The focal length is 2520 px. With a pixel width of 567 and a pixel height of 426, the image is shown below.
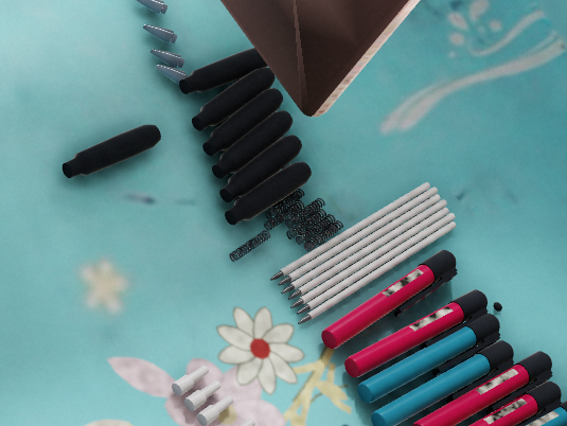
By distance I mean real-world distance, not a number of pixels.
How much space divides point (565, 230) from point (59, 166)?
260 millimetres

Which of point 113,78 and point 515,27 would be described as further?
point 515,27

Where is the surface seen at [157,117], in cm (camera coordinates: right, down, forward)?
(-5.7, -4.4, 114.3)

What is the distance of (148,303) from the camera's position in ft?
3.590

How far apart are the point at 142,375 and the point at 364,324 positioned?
0.110 meters

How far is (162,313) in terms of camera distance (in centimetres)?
109.5

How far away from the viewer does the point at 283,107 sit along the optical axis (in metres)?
1.177

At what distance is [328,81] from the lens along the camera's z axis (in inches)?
30.54

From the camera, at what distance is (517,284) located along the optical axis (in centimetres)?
118.7

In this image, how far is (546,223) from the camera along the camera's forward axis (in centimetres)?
121.3

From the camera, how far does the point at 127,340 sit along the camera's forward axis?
1081 millimetres

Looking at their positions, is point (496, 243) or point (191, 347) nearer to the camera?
point (191, 347)

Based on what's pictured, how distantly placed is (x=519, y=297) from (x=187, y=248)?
170 millimetres

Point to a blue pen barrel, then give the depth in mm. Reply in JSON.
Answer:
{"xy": [427, 357], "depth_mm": 1131}

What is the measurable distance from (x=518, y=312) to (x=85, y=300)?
0.219 meters

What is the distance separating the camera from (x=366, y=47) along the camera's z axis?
75.7cm

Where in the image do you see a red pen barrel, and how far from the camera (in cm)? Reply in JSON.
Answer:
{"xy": [430, 425], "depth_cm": 111.4}

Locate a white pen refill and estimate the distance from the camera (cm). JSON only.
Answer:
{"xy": [312, 285], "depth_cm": 113.2}

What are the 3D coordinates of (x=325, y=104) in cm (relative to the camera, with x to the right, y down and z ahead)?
(1.3, -3.4, 78.4)
